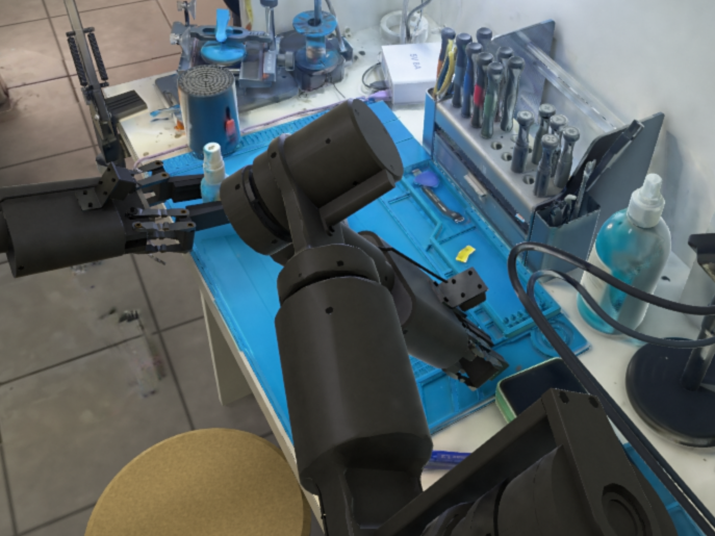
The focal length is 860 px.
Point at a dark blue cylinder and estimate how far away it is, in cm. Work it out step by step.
Pixel: (218, 118)
Endpoints: (182, 112), (237, 107)
Size in the image = sqrt((237 - 182)^2 + (112 - 107)^2) = 55 px
True size ≈ 6.1 cm
Distance = focal length * true size / size in the image = 860 * 6.1 / 55 = 95.4 cm
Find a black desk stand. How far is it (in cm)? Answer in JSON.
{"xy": [674, 408], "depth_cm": 80.4}
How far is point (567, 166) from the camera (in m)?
0.890
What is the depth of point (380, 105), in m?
1.113
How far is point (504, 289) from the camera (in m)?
0.914
